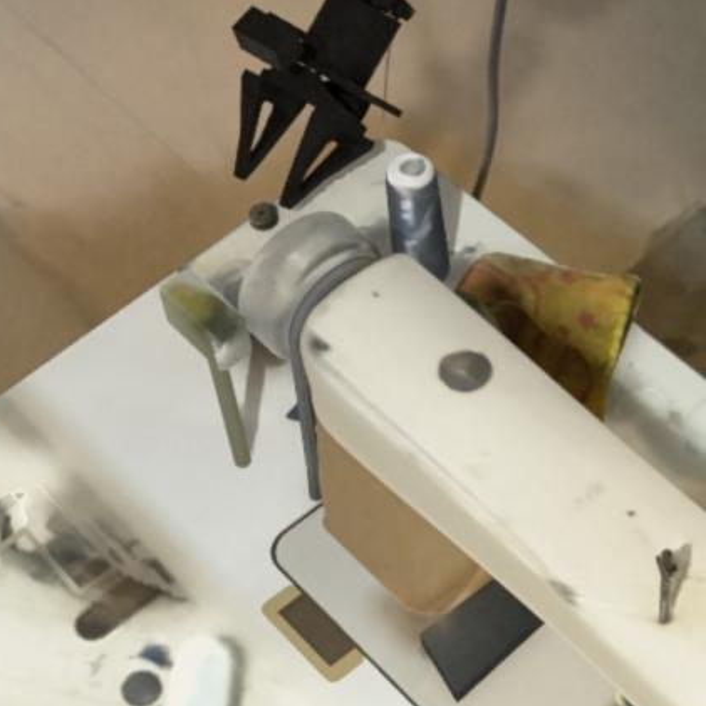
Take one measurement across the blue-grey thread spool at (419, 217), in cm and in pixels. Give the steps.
Physical size ≈ 3.7 cm
Edges: (389, 222), (442, 215)
Size in the image = √((442 - 389)² + (222 - 215)²) = 53 px
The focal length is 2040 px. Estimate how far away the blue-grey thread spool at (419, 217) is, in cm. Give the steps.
Depth = focal length × physical size / size in the image = 2040 × 3.7 / 53 = 142.4 cm
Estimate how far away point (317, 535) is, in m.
1.336
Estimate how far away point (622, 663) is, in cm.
103.2
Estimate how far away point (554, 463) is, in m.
1.082
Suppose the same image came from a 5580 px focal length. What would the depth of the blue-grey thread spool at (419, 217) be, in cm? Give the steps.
Depth = focal length × physical size / size in the image = 5580 × 3.7 / 53 = 389.5 cm
